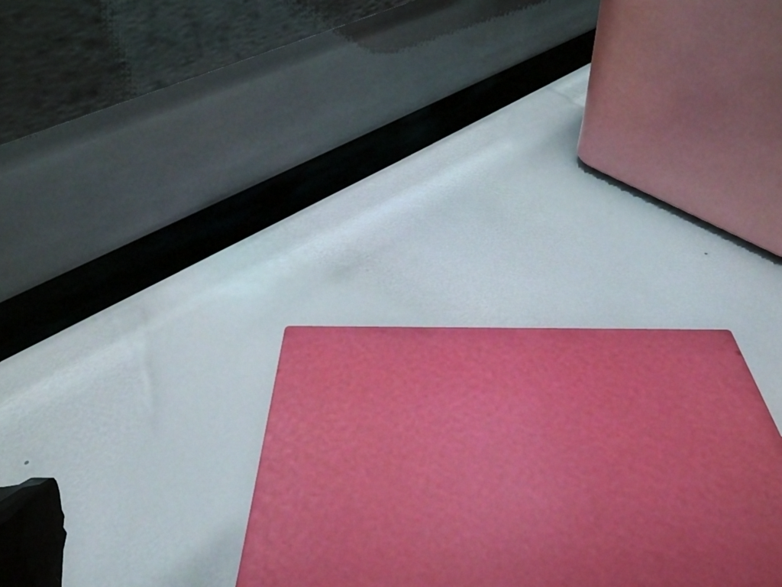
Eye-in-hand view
Distance from the end of the fingers to point column 247, row 50, please. [cm] Leave out the unit. Answer: 11.6
Determine whether the gripper is lined up with point column 448, row 76 to a tolerance of 4 centimetres. Write 1 for yes and 0 for no. Answer: 0
Calculate the end-effector-frame translation, excluding approach, that aligns the gripper with point column 505, row 47. [cm] Leave out the unit. Use signs: + is right and up. Answer: +4.2, +8.9
10 centimetres forward along the gripper axis — would that still leave it short of point column 505, row 47? Write 1 for yes and 0 for no. Answer: 1
